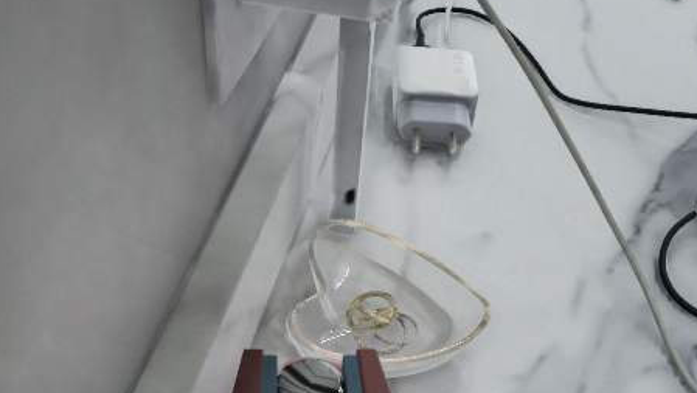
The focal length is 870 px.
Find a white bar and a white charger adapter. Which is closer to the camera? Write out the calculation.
White bar: pixel (345, 188), depth ≈ 41.3 cm
White charger adapter: pixel (447, 98), depth ≈ 47.7 cm
Compare the depths: 41.3 < 47.7
Closer to the camera: white bar
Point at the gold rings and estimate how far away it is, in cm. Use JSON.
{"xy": [377, 316], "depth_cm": 37.4}
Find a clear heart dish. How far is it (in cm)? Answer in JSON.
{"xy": [436, 286], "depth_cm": 38.9}
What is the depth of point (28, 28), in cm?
19.0
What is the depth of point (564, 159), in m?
0.479
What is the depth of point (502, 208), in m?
0.450
